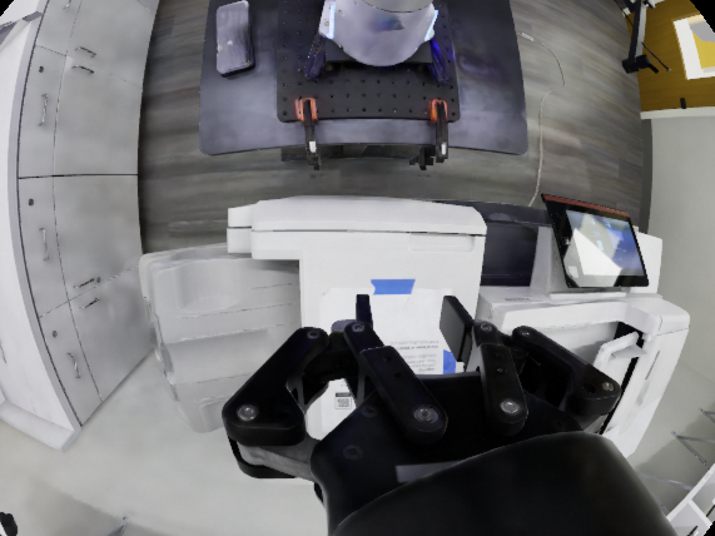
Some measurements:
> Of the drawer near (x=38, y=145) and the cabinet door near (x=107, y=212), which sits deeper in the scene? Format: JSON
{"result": "cabinet door"}
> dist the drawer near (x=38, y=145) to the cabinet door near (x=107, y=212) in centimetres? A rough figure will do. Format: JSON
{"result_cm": 47}
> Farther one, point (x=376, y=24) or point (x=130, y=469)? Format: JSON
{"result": "point (x=130, y=469)"}
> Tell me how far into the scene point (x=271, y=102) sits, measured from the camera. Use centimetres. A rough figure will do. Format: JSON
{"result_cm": 44}
